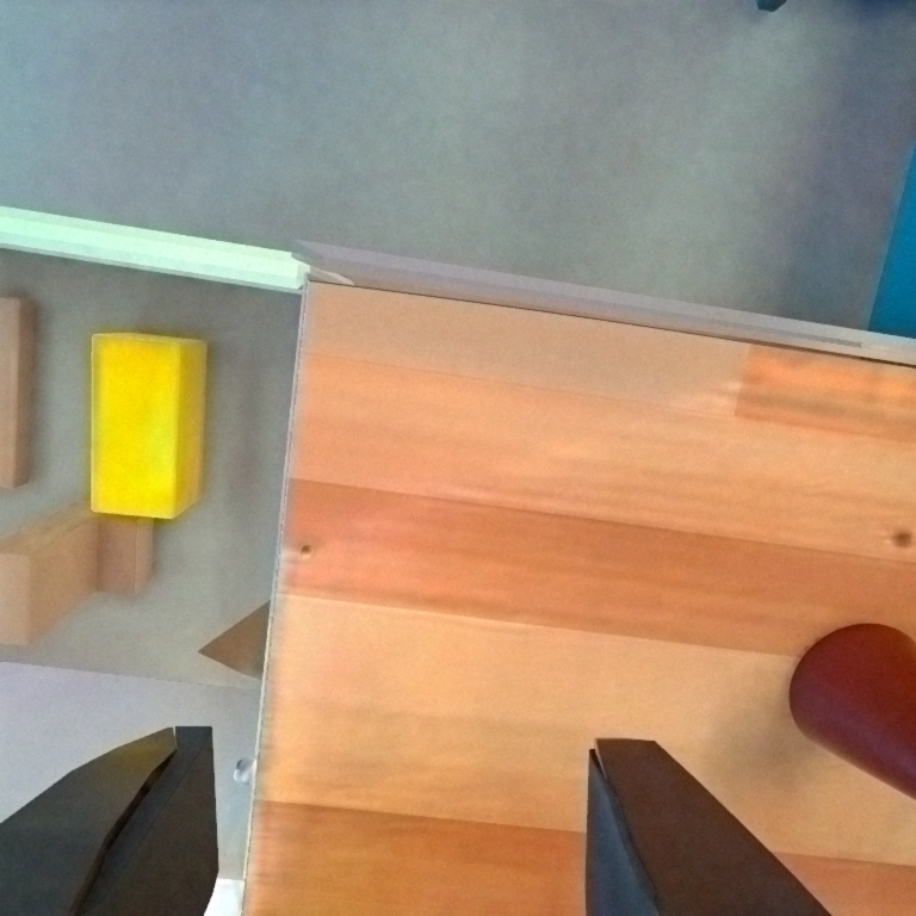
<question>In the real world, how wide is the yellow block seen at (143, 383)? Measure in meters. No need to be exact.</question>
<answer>0.04 m</answer>
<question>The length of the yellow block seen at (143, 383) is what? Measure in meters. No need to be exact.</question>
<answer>0.06 m</answer>
